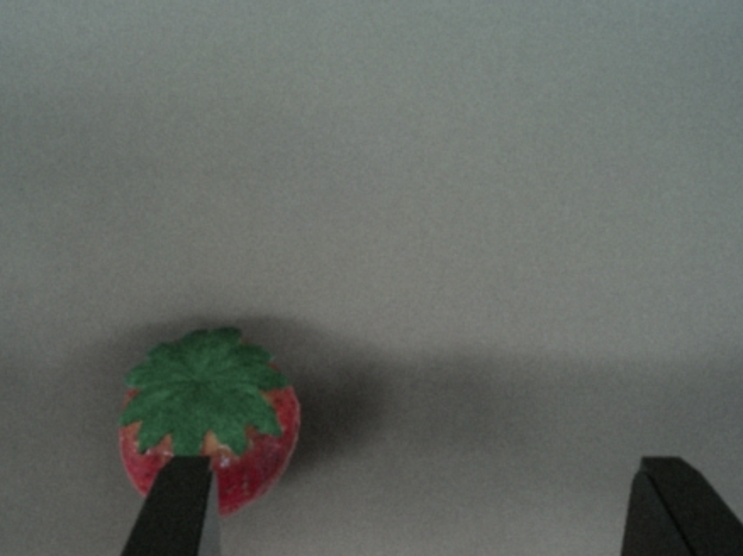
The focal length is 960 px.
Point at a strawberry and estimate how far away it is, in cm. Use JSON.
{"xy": [221, 412], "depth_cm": 15.7}
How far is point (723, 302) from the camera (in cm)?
18.3
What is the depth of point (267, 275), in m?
0.179
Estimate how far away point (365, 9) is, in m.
0.160
